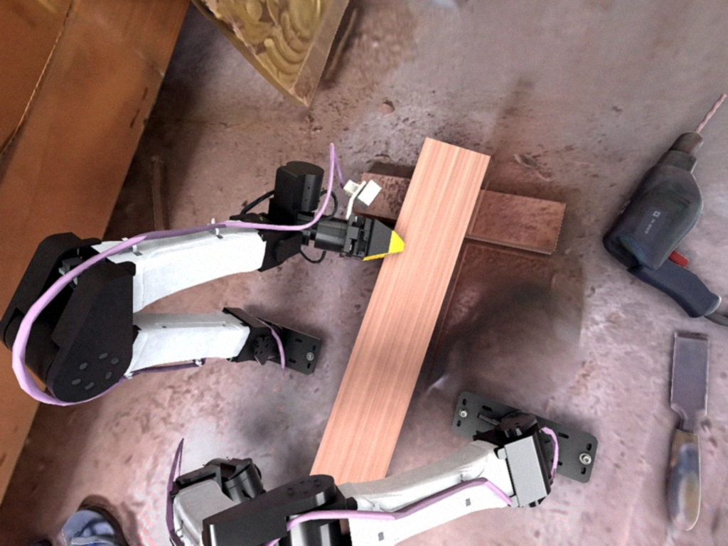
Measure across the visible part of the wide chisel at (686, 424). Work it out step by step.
True size ≈ 26.0 cm
Edge pixels: (682, 528), (691, 334)
Size in the image = √((691 - 682)² + (528 - 334)²) = 194 px
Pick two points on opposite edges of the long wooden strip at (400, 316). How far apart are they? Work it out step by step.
True size ≈ 11.4 cm
Edge pixels: (367, 305), (434, 327)
Size in the image = √((434 - 367)² + (327 - 305)²) = 71 px
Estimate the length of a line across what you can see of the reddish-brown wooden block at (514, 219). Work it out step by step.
True size ≈ 8.7 cm
Edge pixels: (509, 246), (519, 195)
Size in the image = √((519 - 509)² + (246 - 195)²) = 52 px
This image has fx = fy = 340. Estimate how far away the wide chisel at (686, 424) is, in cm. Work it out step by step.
Distance = focal length × true size / size in the image = 340 × 26.0 / 194 = 45.6 cm
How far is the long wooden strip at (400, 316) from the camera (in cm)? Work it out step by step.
Distance = focal length × true size / size in the image = 340 × 11.4 / 71 = 54.6 cm
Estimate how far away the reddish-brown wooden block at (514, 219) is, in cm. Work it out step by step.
Distance = focal length × true size / size in the image = 340 × 8.7 / 52 = 56.9 cm
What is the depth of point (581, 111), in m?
0.596
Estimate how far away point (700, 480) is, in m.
0.477
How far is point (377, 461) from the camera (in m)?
0.538
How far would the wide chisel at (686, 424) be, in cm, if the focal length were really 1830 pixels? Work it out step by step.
Distance = focal length × true size / size in the image = 1830 × 26.0 / 194 = 245.3 cm
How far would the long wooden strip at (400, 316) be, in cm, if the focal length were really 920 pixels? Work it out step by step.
Distance = focal length × true size / size in the image = 920 × 11.4 / 71 = 147.7 cm
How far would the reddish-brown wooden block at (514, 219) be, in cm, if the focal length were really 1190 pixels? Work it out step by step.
Distance = focal length × true size / size in the image = 1190 × 8.7 / 52 = 199.1 cm
